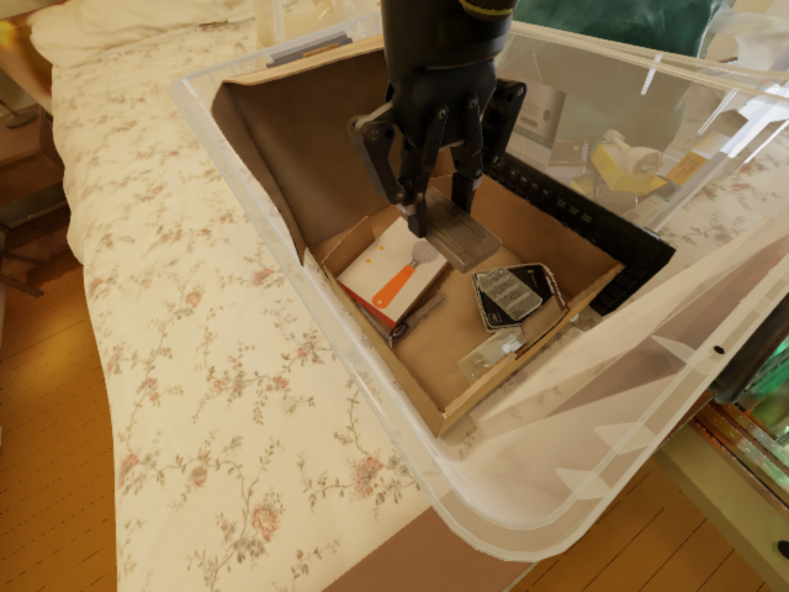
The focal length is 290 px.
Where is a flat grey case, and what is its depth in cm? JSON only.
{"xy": [455, 242], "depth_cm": 25.0}
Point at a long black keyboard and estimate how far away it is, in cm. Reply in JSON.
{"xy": [646, 248], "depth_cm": 33.5}
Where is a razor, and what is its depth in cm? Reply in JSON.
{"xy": [402, 329], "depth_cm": 41.9}
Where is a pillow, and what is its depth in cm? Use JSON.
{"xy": [56, 45], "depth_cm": 100.0}
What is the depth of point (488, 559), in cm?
23.7
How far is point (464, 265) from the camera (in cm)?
23.9
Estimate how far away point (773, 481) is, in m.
0.297
